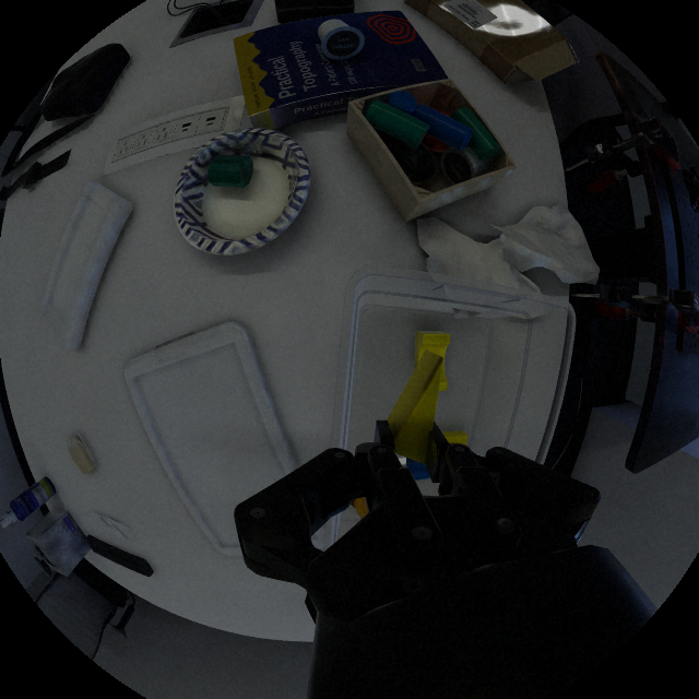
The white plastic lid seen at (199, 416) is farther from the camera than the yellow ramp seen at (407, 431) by 0.157 m.
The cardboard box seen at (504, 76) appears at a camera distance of 0.228 m.
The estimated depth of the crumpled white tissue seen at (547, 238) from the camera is 0.260 m.
